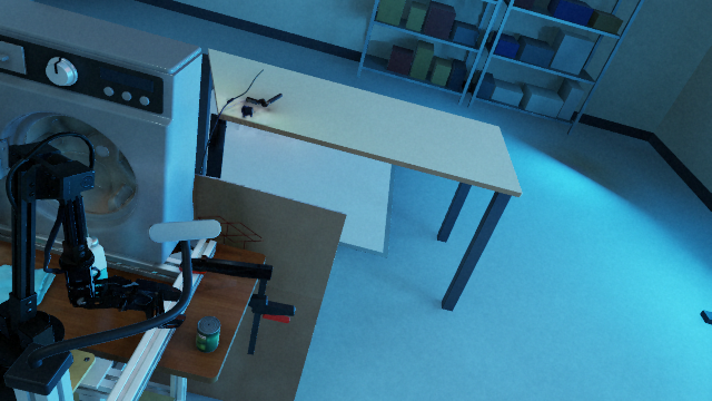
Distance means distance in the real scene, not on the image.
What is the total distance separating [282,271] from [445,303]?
3.853ft

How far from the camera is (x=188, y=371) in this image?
90.6 cm

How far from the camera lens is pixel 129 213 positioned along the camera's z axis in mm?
1010

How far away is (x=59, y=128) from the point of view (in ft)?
3.347

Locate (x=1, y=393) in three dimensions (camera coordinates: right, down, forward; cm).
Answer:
(-51.2, 27.9, 69.2)

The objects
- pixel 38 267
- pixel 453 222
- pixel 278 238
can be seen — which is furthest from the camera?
pixel 453 222

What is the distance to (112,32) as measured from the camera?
886 mm

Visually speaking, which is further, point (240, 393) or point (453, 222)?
point (453, 222)

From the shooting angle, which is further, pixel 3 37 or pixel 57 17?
pixel 57 17

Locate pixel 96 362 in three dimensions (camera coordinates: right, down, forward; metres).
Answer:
(-0.450, 0.280, 0.829)

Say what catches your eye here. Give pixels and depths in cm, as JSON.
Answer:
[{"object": "green can", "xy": [210, 324], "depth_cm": 93.2}, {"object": "washing machine dial", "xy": [57, 67], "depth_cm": 81.5}, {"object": "washing machine soap drawer", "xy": [11, 59], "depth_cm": 83.1}]

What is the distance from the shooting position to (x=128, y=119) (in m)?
0.860

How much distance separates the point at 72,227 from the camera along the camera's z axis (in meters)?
0.700

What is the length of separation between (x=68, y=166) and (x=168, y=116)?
26.3 centimetres

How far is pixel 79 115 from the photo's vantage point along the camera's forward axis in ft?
2.841

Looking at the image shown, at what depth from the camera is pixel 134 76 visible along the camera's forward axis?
2.719 ft

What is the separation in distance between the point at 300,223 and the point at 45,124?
23.10 inches

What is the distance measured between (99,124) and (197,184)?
318 millimetres
